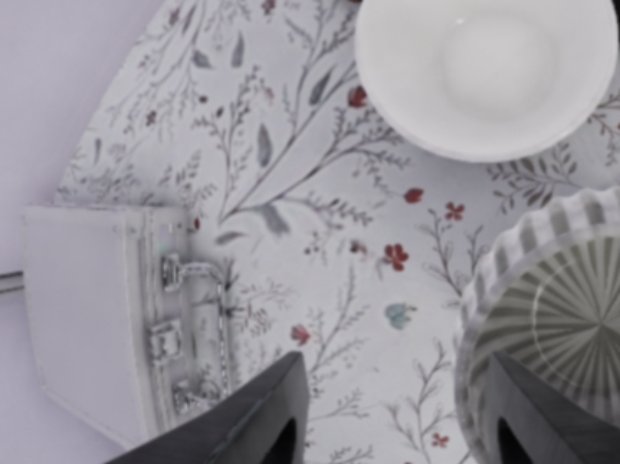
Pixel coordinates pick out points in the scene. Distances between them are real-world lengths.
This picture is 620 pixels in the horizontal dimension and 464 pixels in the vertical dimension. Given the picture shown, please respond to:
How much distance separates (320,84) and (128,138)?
0.660 feet

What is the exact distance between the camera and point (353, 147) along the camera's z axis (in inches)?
10.51

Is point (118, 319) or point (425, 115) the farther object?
point (118, 319)

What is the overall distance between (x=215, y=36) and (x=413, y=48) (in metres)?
0.170

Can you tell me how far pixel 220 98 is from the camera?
12.53 inches

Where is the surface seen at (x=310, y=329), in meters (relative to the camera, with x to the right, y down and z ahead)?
(-0.001, 0.066, 0.294)

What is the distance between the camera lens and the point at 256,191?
30.6 cm

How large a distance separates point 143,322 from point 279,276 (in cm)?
11.0

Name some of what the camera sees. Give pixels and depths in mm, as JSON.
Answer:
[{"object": "silver poker case", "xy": [120, 352], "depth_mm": 308}, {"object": "white bowl", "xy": [521, 12], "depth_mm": 202}]

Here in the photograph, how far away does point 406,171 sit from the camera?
0.251 meters

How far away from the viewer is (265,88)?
29.7cm

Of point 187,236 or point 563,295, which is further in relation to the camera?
point 187,236

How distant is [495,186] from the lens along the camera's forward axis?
8.87 inches

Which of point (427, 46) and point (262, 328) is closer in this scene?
point (427, 46)

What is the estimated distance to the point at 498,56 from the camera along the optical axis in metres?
0.213

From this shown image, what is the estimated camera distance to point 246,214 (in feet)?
1.025

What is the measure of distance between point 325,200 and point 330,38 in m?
0.107

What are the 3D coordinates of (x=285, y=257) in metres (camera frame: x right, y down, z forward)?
(-0.017, 0.017, 0.298)
